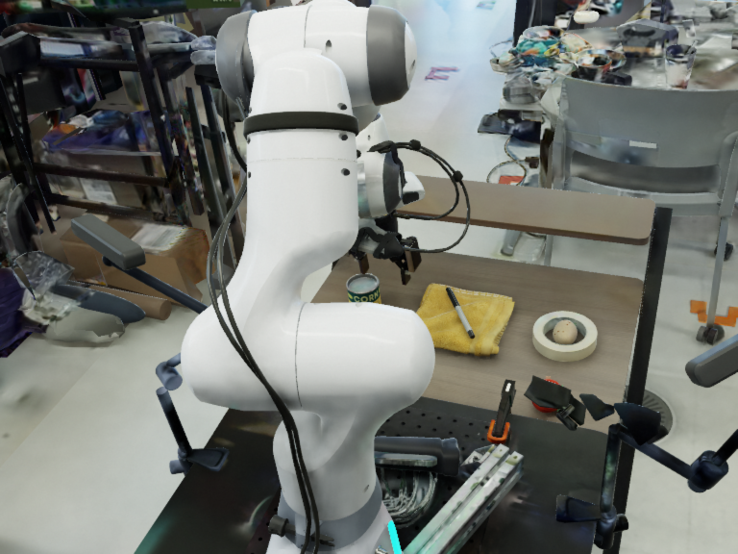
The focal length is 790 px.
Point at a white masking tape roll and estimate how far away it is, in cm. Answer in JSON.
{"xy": [551, 320], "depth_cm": 146.9}
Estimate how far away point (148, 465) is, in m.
2.234
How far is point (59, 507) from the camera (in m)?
2.145
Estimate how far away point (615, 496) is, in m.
1.580
